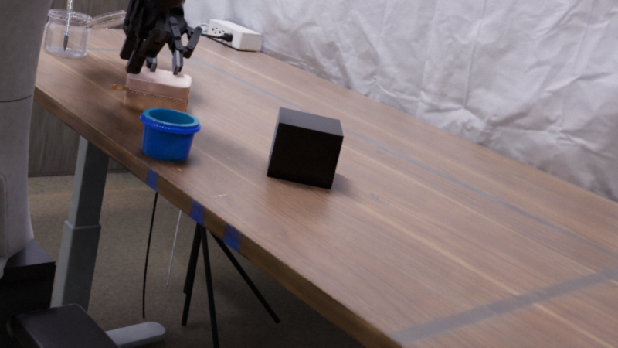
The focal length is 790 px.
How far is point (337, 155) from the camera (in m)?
1.044
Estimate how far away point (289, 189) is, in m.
1.027
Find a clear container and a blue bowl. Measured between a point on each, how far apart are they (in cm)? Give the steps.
Clear container: pixel (72, 31), depth: about 146.5 cm
Blue bowl: pixel (167, 131), depth: about 100.9 cm
Difference across the image: about 29.2 cm
Depth difference = 146.5 - 100.9 = 45.6 cm
Total distance = sqrt(difference across the image^2 + depth difference^2) = sqrt(29.2^2 + 45.6^2) = 54.1 cm
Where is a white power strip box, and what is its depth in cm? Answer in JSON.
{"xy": [215, 29], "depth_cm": 198.1}
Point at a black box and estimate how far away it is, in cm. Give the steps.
Position in the image: (294, 146)
Opposite edges: (272, 141), (339, 156)
Size in pixels = sqrt((339 - 272)^2 + (156 - 141)^2) = 69 px
Actual size: about 8.9 cm
Depth = focal length * actual size / size in pixels = 790 * 8.9 / 69 = 101.9 cm
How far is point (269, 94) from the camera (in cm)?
153.3
